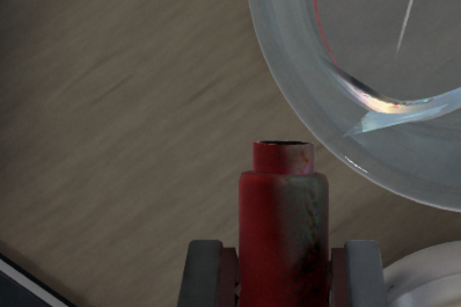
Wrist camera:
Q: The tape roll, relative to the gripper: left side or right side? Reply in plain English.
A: The tape roll? right.
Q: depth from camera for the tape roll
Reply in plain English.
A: Roughly 10.6 inches from the viewpoint.
